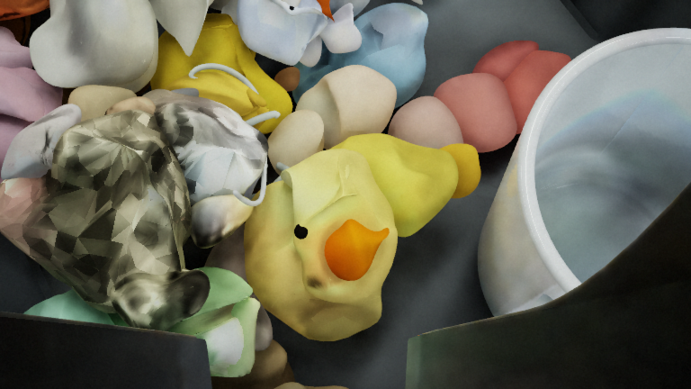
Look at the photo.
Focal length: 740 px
[INFO] the spot at pixel column 318, row 324/the camouflage plush toy seen at column 147, row 169 closer to camera: the camouflage plush toy seen at column 147, row 169
[INFO] range the camouflage plush toy seen at column 147, row 169 to the spot at pixel column 573, row 40: 17.4 centimetres
[INFO] the spot at pixel column 242, row 326 camera distance: 19.5 centimetres
[INFO] depth at the spot at pixel column 327, row 189: 18.4 centimetres
